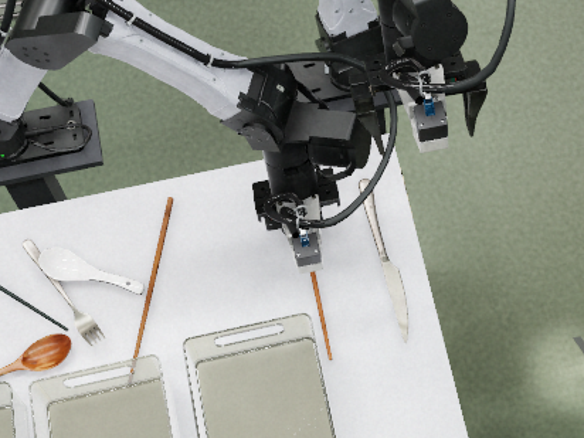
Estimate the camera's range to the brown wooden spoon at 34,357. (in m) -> Maybe 1.88 meters.
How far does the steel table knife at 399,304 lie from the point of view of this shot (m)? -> The depth is 1.86 meters.
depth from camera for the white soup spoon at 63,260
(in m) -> 1.93 meters or so.
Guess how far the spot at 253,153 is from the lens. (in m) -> Approximately 2.71 meters.
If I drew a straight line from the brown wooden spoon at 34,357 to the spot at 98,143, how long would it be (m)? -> They're about 0.30 meters apart.
